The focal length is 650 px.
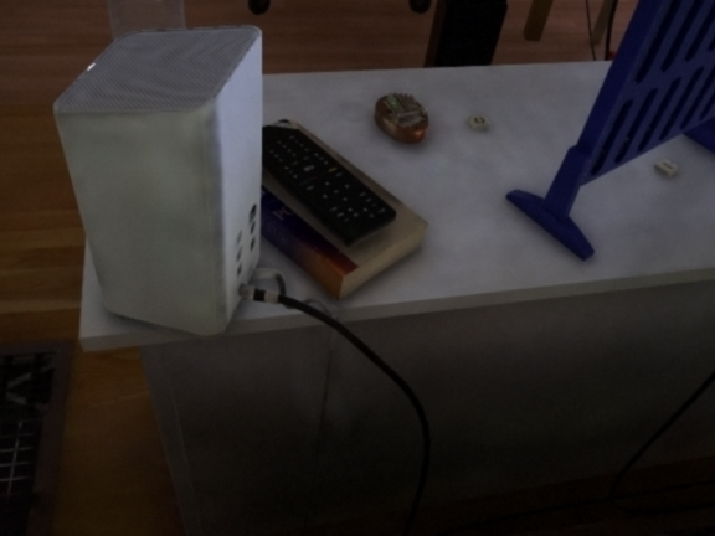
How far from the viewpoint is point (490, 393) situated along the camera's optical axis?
0.731 meters

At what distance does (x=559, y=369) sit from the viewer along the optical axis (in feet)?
2.369

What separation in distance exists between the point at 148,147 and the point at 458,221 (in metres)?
0.336

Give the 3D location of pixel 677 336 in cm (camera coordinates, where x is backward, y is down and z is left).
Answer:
(-72.5, 7.6, -35.0)

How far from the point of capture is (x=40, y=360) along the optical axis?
1.175 meters

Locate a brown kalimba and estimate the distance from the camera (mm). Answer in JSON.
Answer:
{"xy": [412, 124], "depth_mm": 690}

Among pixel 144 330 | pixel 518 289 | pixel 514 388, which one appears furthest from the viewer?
pixel 514 388

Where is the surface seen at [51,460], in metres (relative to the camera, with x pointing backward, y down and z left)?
(-1.051, 0.315, 0.500)

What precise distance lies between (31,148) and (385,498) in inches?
48.03

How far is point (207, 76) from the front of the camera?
37.2 centimetres

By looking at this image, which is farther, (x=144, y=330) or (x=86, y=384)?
(x=86, y=384)

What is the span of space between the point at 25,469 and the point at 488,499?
0.760m

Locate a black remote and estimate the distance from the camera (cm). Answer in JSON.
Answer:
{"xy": [329, 205], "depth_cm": 54.1}

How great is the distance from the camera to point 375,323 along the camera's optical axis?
57.9 centimetres

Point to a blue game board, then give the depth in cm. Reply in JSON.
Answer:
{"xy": [669, 73], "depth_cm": 55.5}

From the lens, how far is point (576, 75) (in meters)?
0.827

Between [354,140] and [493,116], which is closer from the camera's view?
[354,140]

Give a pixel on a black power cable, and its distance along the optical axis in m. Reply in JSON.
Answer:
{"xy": [672, 418], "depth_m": 0.809}

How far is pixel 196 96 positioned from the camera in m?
0.357

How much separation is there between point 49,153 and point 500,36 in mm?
1436

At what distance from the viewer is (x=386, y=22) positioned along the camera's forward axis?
213.7cm

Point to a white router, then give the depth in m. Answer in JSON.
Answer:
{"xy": [199, 218], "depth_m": 0.403}
